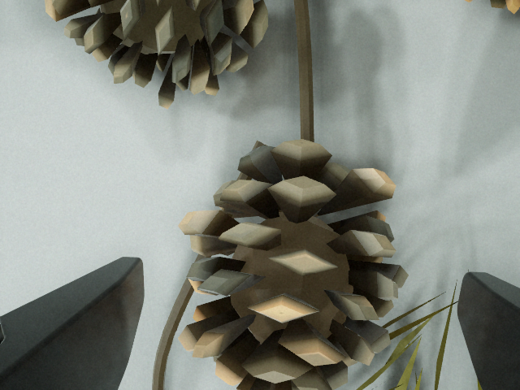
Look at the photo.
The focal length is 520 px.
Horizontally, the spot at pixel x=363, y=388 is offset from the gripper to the right.
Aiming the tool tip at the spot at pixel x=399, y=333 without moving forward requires 2.3 centimeters right and 1.5 centimeters down.
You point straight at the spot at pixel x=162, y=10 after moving 2.8 centimeters left and 5.5 centimeters up.
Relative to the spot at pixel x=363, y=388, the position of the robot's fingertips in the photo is higher.
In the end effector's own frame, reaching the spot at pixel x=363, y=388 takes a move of 1.7 centimeters right, 3.5 centimeters down and 1.0 centimeters forward.
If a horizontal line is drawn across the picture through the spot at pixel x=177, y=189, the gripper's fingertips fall below it.
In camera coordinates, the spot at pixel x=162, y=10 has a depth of 10.3 centimeters.
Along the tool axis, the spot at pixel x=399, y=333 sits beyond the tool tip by 0.5 centimeters.
